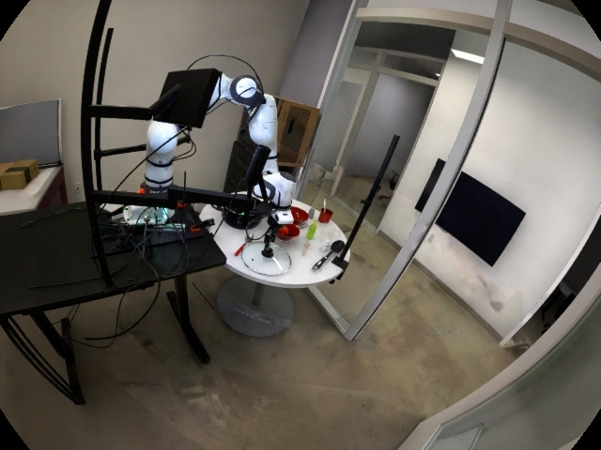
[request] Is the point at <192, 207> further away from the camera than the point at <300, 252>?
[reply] no
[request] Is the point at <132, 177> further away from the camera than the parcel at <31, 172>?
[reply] yes
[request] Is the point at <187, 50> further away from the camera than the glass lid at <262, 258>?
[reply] yes
